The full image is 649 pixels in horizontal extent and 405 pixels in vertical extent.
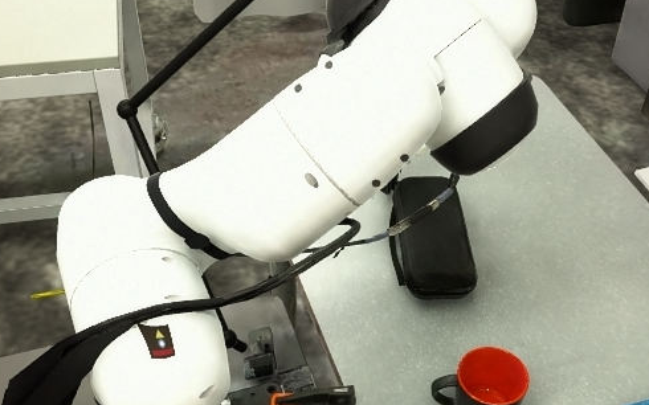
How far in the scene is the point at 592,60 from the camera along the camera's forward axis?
3.094 metres

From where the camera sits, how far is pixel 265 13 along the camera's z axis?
3211 mm

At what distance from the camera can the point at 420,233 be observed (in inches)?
48.82

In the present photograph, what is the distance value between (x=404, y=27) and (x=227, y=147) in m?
0.173

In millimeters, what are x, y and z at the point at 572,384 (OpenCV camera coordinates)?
(337, 247, 1110)

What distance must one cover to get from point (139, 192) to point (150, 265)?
0.062 meters

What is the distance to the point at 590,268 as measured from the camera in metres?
1.272

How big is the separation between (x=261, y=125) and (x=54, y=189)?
79.57 inches

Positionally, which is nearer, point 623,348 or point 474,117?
point 474,117

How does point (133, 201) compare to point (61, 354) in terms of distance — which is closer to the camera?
point (61, 354)

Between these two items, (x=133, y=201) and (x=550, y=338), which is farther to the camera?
(x=550, y=338)

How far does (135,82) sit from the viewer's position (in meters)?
2.442

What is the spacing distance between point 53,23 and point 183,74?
4.788 feet

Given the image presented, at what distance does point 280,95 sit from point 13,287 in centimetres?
178.7

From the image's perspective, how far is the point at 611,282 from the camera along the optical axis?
1.250 metres

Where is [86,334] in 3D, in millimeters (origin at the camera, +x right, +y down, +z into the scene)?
(-170, 95, 598)

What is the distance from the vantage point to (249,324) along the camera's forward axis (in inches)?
46.07

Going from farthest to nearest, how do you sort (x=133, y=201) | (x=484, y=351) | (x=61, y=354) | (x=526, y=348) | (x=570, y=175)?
1. (x=570, y=175)
2. (x=526, y=348)
3. (x=484, y=351)
4. (x=133, y=201)
5. (x=61, y=354)

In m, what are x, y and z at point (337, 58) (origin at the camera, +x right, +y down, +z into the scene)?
(0.010, -0.109, 0.641)

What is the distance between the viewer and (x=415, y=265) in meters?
1.193

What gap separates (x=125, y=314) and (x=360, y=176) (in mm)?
201

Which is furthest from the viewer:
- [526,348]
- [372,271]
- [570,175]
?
[570,175]

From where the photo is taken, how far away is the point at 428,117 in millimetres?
632
